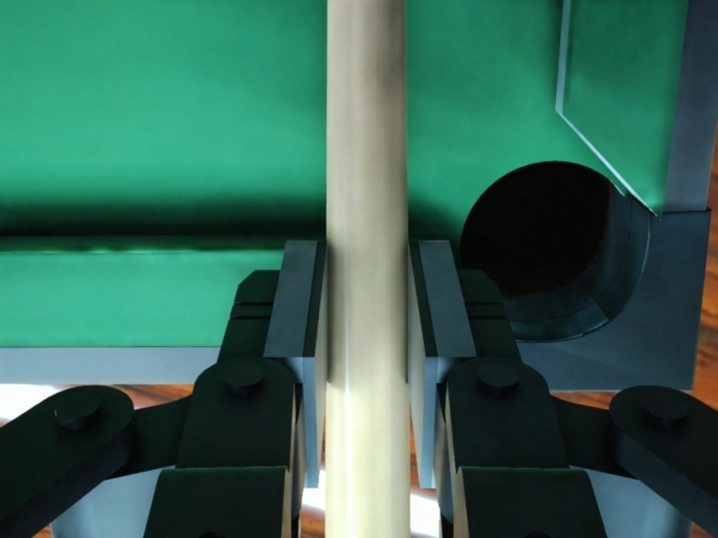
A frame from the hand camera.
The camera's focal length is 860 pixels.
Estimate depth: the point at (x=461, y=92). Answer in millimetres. 173
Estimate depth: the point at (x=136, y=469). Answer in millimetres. 97
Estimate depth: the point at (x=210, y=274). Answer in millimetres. 171
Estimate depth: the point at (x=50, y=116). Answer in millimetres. 175
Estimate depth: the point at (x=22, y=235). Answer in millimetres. 183
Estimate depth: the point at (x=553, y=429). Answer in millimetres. 96
